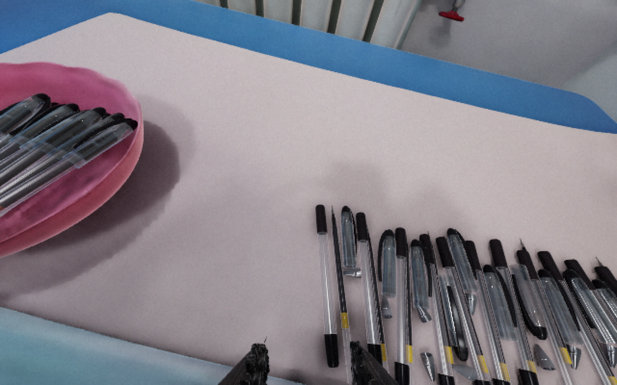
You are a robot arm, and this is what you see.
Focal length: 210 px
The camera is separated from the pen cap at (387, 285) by 6.7 inches.
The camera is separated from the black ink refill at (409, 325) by 6.4 inches.
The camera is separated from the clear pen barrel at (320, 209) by 8.0 inches.
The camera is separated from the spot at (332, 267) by 7.2 inches.
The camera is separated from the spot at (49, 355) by 4.5 inches.
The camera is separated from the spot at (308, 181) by 9.1 inches.
